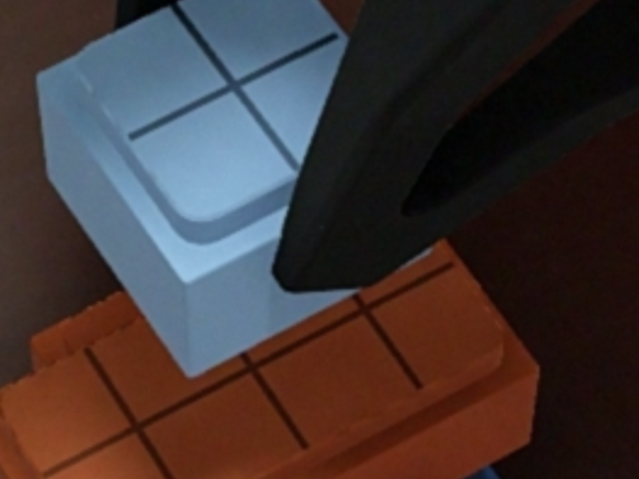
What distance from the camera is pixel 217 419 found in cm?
35.7

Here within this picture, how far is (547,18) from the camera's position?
0.272 metres

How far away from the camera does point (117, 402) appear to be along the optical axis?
358mm

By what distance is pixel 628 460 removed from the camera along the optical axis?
1.393ft

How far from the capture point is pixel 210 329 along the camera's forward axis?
12.43 inches

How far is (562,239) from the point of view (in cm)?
44.4

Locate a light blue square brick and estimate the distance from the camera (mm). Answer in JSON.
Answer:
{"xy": [151, 122], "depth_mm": 311}

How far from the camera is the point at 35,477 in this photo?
0.355 m

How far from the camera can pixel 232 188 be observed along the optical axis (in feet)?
1.006

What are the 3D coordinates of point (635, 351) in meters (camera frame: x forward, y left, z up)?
(0.434, -0.046, -0.016)
